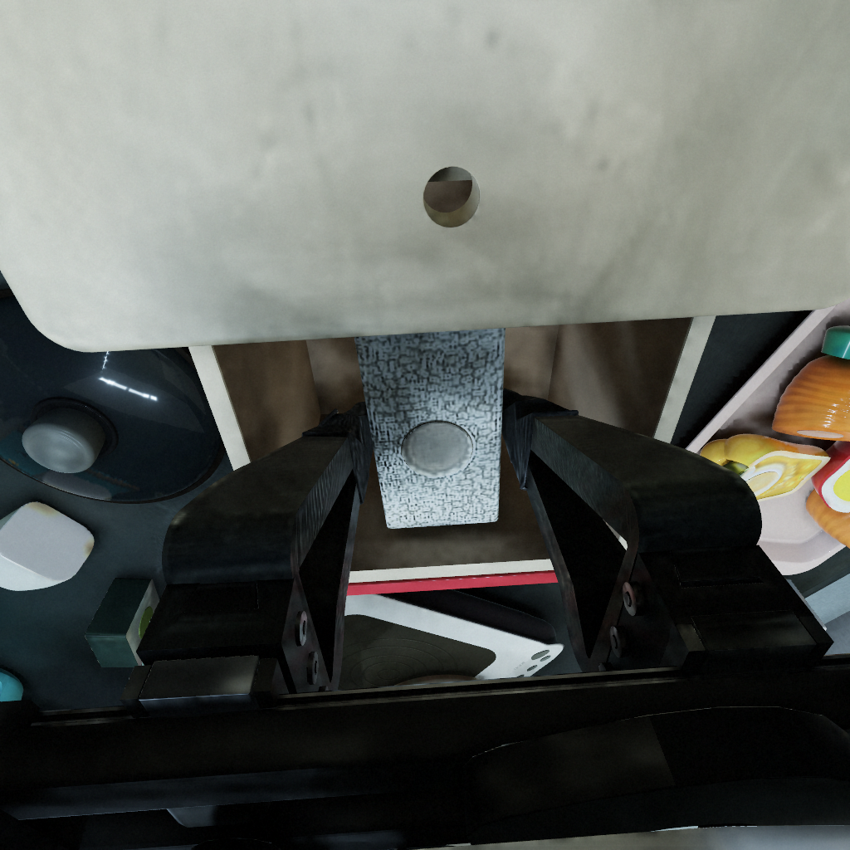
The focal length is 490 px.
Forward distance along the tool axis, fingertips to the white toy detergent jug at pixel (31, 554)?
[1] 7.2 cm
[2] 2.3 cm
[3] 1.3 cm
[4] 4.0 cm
[4]
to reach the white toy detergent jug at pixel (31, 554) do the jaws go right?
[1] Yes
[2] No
[2]
